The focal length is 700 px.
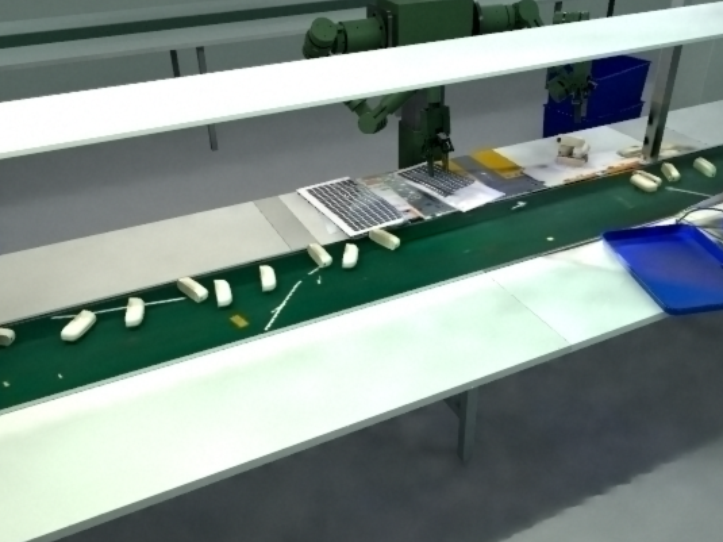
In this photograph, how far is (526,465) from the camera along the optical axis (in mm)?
2380

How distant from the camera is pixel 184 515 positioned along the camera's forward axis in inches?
88.51

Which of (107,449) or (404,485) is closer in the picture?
(107,449)

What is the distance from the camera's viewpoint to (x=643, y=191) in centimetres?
248.1

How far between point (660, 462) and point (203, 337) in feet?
5.276

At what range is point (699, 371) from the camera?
277.2 cm

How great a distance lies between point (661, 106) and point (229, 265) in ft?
5.471

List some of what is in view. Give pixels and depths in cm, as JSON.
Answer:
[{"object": "blue tray", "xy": [668, 266], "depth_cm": 203.1}, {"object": "green conveyor belt", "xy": [38, 342], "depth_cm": 181.2}]

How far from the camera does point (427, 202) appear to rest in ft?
7.971

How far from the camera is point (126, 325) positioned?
72.33 inches

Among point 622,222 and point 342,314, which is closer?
point 342,314

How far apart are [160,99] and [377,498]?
143.4 cm

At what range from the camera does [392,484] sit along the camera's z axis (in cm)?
232.8

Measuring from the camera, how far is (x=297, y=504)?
7.447 ft

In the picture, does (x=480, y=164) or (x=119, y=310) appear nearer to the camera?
(x=119, y=310)

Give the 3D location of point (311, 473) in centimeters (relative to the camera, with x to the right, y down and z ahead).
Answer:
(-16.9, 68.6, 238.0)

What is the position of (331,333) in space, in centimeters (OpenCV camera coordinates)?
(-7.6, 15.9, 180.5)

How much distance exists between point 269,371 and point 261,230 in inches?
28.06
